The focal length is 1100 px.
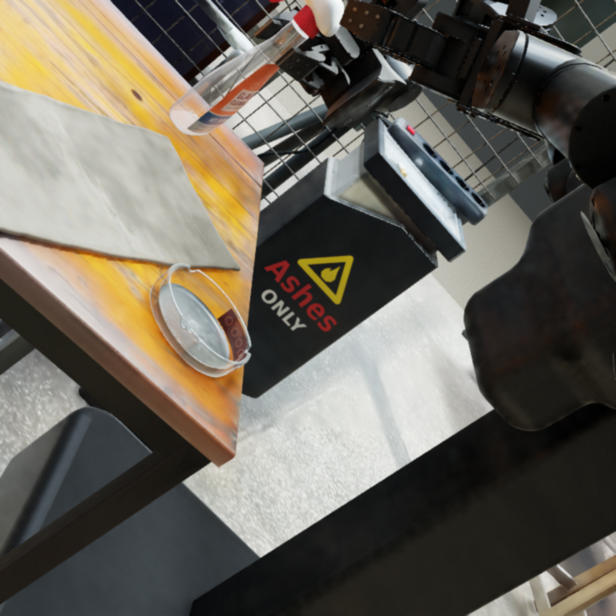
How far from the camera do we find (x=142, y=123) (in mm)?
1199

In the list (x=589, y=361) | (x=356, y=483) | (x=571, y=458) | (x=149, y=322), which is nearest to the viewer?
(x=149, y=322)

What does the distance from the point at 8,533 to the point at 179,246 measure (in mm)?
518

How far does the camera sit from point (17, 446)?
6.181ft

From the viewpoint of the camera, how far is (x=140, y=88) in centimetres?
125.5

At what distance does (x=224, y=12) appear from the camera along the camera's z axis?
2.034 metres

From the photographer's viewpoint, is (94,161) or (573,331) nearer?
(94,161)

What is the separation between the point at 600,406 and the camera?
4.022ft

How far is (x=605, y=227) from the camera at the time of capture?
0.760 meters

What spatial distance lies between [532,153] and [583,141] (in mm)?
1394

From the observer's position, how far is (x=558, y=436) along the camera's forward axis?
123.7 cm

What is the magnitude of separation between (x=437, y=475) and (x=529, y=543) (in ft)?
0.458

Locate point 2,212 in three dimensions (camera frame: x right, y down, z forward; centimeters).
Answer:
(-23.5, -7.4, 84.8)

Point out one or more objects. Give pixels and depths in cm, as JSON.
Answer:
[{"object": "clear round ashtray", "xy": [187, 329], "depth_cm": 93.9}, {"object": "black wire mesh fence", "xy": [530, 168], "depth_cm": 218.1}, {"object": "grey cloth", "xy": [87, 174], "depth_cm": 101.0}, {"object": "clear spray bottle", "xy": [244, 78], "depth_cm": 118.7}, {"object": "dark grey power strip", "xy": [414, 141], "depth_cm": 203.8}]

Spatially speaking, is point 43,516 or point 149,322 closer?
point 149,322

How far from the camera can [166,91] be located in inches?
51.84

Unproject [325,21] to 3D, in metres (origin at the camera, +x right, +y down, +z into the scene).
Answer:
(0.018, -0.304, 1.167)

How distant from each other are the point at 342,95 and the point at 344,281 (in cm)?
70.5
